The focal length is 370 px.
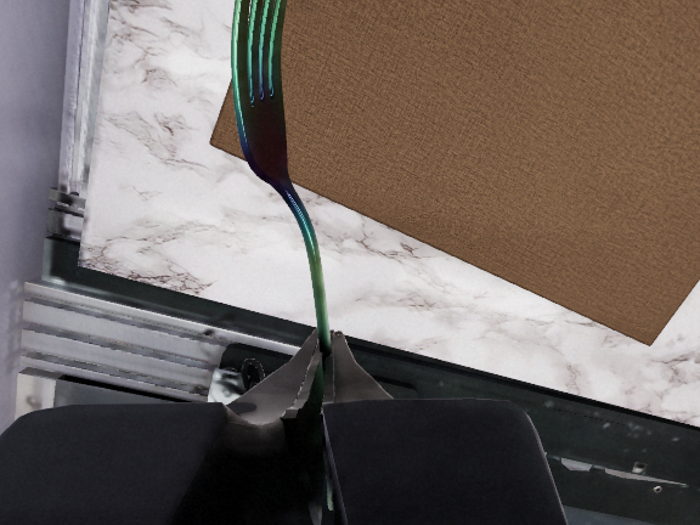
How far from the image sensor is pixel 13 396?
1.178ft

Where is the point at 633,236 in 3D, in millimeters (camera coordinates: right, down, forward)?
(268, -25, 348)

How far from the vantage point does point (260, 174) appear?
83 millimetres

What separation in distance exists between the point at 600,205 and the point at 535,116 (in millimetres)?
106

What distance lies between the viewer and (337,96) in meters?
0.301

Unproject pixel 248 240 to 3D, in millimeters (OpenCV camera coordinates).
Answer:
(-92, -21, 331)

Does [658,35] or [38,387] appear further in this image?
[38,387]

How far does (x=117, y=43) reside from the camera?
11.18 inches

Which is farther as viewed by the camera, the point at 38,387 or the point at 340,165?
the point at 38,387

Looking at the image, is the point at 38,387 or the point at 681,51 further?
the point at 38,387

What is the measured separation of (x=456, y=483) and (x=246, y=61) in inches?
3.06

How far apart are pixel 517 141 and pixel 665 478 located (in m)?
0.441

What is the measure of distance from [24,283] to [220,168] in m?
0.214

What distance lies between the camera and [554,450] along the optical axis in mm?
415

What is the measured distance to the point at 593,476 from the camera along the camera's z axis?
429 millimetres

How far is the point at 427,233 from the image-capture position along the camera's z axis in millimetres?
337

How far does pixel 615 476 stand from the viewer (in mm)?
430
